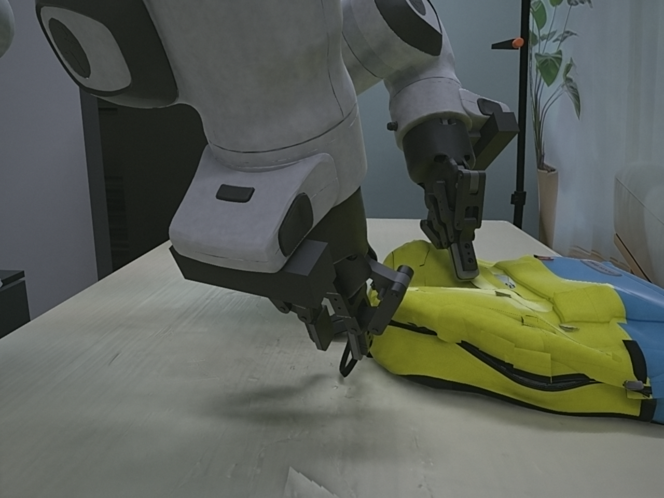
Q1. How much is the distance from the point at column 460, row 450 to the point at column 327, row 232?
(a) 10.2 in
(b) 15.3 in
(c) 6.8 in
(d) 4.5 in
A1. (c)

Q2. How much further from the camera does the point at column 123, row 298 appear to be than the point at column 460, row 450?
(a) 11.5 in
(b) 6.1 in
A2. (a)

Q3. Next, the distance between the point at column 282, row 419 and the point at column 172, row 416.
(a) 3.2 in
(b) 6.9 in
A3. (a)

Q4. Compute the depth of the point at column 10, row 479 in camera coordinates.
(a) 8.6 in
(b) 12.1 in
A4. (b)

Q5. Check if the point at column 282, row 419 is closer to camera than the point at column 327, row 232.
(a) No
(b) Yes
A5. (a)

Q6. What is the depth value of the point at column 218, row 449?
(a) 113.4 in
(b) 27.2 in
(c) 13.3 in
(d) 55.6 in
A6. (c)

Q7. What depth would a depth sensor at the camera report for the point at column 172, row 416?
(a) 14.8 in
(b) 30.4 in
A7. (a)

